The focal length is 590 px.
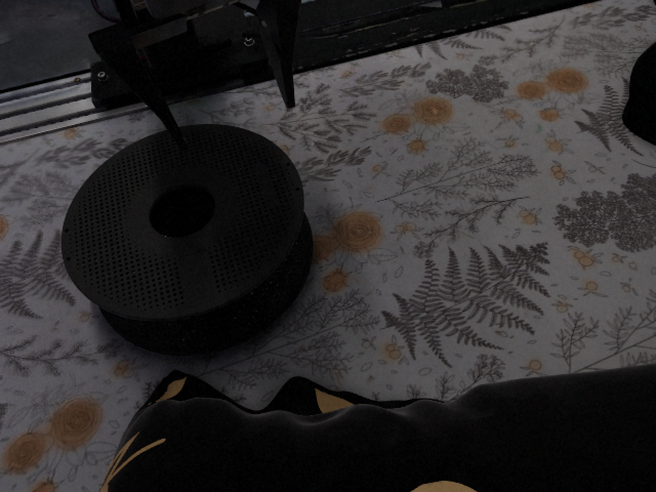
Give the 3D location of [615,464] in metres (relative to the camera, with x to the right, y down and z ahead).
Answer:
(0.108, 0.082, 0.222)

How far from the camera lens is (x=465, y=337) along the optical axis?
46.9cm

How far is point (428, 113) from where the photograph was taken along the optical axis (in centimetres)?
61.7

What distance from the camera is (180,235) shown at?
1.806ft

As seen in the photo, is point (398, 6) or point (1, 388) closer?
point (1, 388)

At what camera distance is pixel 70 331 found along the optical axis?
508 millimetres

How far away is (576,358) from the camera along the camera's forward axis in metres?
0.45

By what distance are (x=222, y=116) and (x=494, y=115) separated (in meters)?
0.29

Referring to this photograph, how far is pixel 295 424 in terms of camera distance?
309 millimetres

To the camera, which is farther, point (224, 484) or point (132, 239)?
point (132, 239)

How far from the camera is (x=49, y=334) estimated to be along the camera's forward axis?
1.666 ft

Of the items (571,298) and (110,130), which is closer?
(571,298)

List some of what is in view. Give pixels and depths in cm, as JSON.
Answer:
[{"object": "dark grey round spool", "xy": [145, 216], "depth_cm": 48.3}]

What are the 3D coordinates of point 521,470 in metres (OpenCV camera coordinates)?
(0.072, 0.084, 0.221)

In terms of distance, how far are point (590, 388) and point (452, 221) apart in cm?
26.3

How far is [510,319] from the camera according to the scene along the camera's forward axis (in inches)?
18.68

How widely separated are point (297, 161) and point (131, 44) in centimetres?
26.4

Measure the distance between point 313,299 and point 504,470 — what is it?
11.61 inches
